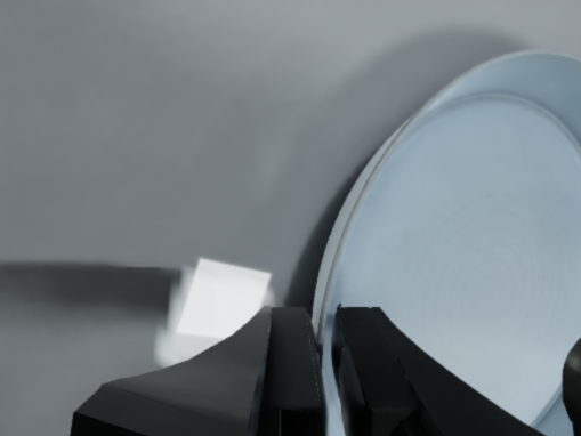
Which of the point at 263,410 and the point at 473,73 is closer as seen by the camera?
the point at 263,410

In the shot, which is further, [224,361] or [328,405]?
[328,405]

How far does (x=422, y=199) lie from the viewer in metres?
0.13

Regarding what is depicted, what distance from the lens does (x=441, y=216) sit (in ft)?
0.43

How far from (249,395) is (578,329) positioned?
20.0 cm

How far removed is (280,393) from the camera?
0.06 metres

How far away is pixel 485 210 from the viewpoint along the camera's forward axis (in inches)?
5.53

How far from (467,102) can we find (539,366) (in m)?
0.13

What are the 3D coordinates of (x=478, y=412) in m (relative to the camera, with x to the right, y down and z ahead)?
(0.030, 0.031, 0.058)

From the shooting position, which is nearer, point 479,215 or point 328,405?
point 328,405

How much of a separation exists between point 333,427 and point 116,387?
9.6 centimetres

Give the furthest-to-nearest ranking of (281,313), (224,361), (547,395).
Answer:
(547,395) > (281,313) > (224,361)

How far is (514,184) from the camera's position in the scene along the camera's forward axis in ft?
0.48

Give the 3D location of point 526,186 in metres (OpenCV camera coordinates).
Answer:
(0.097, -0.013, 0.148)

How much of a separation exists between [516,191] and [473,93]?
1.85 inches

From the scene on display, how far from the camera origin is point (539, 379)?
16.9 cm

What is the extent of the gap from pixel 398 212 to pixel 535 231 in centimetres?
7.5

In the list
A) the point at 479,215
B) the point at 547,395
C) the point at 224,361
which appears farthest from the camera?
the point at 547,395

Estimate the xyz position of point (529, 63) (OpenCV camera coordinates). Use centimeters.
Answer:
(7.8, -5.0, 11.7)

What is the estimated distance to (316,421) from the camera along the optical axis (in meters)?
0.06

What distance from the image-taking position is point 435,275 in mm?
134

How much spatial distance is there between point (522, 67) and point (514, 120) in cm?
2.7

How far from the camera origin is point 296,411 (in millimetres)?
61
